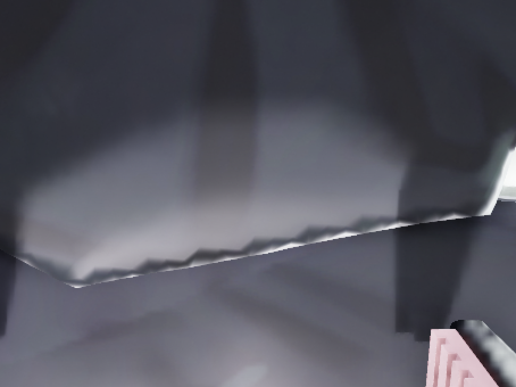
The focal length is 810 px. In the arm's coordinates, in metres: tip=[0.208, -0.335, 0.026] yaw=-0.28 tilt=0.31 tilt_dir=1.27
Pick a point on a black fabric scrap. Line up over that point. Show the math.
Black fabric scrap: pixel (349, 46)
Going straight down, the gripper lands at: (188, 353)
Gap right in the picture ≈ 0.024 m
Gap up in the picture ≈ 0.047 m
Picture right, in the arm's axes = (cos(yaw), sin(yaw)) = (cos(-0.28), sin(-0.28)) = (0.961, -0.276)
Picture up, in the arm's axes = (-sin(yaw), cos(yaw)) = (0.276, 0.961)
Move = gap right × picture right + gap up × picture up = 0.024 × (0.961, -0.276) + 0.047 × (0.276, 0.961) = (0.036, 0.039) m
Goal = tip + move = (0.208, -0.335) + (0.036, 0.039) = (0.244, -0.296) m
Distance to move = √(0.036² + 0.039²) = 0.053 m
Lined up to begin with (within 0.02 m)? 0.053 ≥ 0.02, so no
